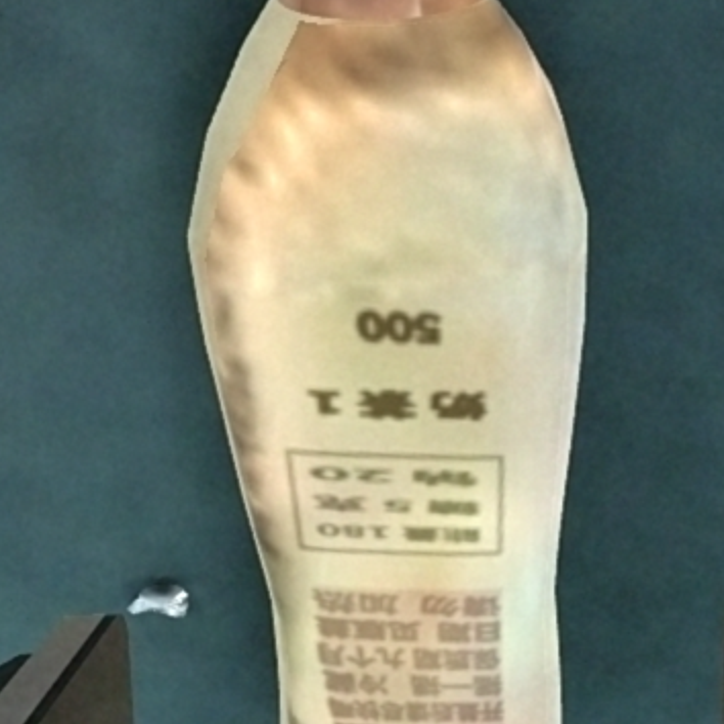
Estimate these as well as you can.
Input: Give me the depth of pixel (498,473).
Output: About 16.5 centimeters.
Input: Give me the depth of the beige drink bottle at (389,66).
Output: About 14.2 centimeters.
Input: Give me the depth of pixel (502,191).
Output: About 14.4 centimeters.
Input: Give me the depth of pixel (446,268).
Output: About 14.6 centimeters.
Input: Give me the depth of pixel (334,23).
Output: About 14.4 centimeters.
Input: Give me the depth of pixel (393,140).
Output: About 14.3 centimeters.
